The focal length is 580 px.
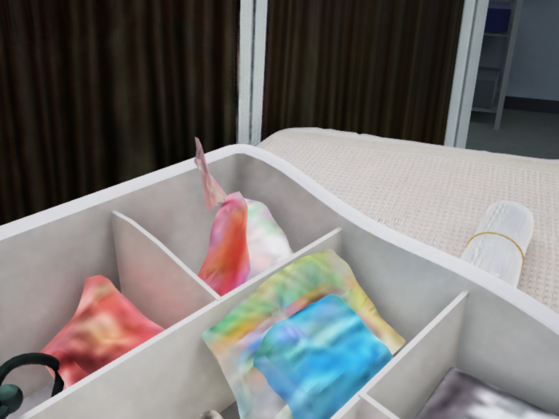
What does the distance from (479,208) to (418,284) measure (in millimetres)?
588

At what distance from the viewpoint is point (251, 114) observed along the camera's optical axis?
0.987m

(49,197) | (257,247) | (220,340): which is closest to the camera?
(220,340)

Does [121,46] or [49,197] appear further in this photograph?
[49,197]

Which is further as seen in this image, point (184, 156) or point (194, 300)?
point (184, 156)

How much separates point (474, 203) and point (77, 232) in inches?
25.57

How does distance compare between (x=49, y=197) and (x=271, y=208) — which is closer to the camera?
(x=271, y=208)

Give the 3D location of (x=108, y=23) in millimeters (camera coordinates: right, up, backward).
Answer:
(-254, 276, -858)

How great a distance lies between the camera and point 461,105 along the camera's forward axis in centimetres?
135.1

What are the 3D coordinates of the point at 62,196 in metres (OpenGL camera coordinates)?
(-0.369, 0.023, -0.982)

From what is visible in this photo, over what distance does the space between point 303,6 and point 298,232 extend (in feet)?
2.733

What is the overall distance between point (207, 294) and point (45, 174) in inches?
34.71

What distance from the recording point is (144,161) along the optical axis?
0.985 metres

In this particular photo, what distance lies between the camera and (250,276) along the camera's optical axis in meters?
0.181

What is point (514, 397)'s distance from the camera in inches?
6.34

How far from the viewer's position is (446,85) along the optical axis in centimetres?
132.1

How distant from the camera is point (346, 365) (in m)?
0.157

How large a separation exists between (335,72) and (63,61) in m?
0.481

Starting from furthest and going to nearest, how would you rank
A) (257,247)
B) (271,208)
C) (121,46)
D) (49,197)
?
(49,197), (121,46), (271,208), (257,247)

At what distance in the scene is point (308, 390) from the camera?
149mm

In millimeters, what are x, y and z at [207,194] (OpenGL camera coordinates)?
(-21, 4, -171)

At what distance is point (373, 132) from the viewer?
1.223 metres

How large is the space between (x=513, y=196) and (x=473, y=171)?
0.295 ft
